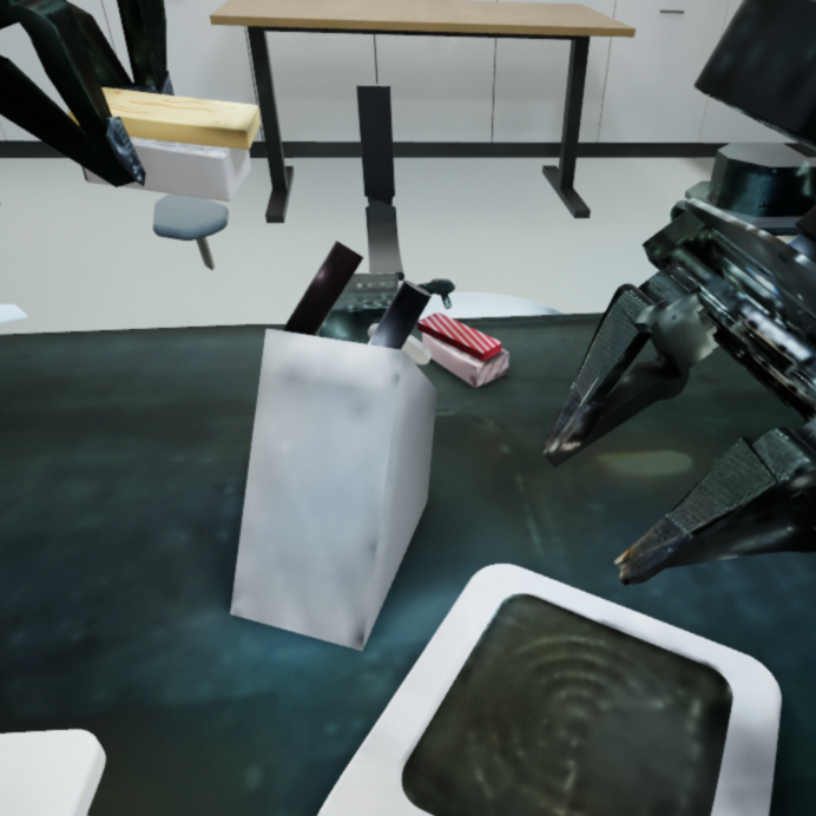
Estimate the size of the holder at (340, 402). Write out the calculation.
Physical span ≈ 15.3 cm
Edges: (318, 638), (355, 343)
Span in the image = √((355 - 318)² + (638 - 343)²) = 297 px
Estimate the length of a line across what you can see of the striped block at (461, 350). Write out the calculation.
Physical span ≈ 8.3 cm
Edges: (418, 329), (506, 373)
Span in the image = √((506 - 418)² + (373 - 329)²) = 98 px
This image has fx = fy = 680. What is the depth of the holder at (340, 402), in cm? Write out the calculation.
Depth = focal length · physical span / span in the image = 680 · 15.3 / 297 = 35.0 cm
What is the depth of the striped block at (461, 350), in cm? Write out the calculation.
Depth = focal length · physical span / span in the image = 680 · 8.3 / 98 = 57.6 cm
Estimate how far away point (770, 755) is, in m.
0.28
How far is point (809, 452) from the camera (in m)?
0.20
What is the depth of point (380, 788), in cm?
26.3
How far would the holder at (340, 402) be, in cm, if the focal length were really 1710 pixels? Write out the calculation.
Depth = focal length · physical span / span in the image = 1710 · 15.3 / 297 = 88.1 cm
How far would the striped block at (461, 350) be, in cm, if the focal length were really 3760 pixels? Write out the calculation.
Depth = focal length · physical span / span in the image = 3760 · 8.3 / 98 = 318.4 cm
